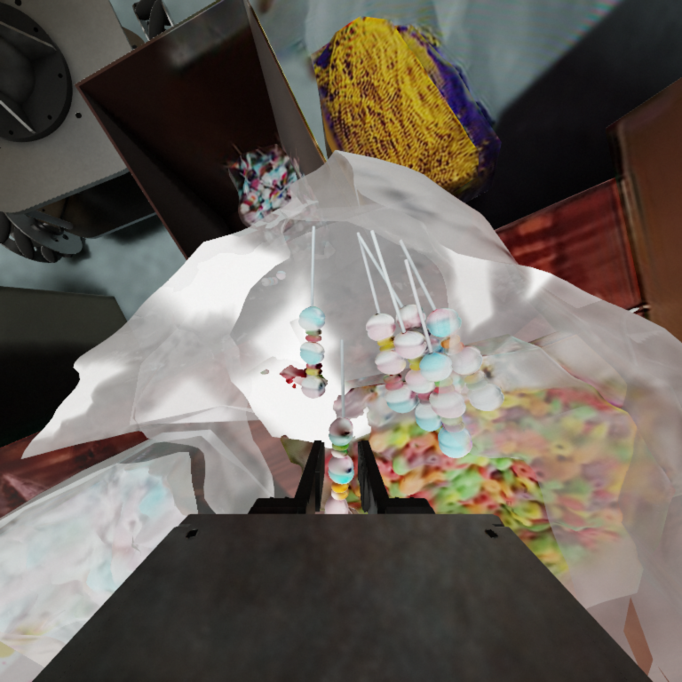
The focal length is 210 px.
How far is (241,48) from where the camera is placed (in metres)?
0.39

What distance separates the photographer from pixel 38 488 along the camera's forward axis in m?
0.25

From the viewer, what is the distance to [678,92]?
19.9 cm

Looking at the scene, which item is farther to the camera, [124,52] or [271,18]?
[271,18]

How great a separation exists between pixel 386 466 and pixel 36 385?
847mm

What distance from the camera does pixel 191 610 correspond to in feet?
0.20

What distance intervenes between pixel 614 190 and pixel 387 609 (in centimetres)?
46.4

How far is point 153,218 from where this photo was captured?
0.78 meters

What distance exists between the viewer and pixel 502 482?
0.23 m

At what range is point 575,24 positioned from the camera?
810 mm

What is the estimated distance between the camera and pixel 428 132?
590mm

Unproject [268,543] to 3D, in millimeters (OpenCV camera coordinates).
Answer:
(-28, 78, 82)

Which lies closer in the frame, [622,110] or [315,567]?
[315,567]

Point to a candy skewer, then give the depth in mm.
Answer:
(344, 473), 209 mm

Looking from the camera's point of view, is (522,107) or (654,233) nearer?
(654,233)

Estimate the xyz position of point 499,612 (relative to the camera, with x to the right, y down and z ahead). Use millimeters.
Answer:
(45, 78, 61)

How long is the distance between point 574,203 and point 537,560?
0.38m

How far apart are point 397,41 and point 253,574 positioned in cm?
106.5
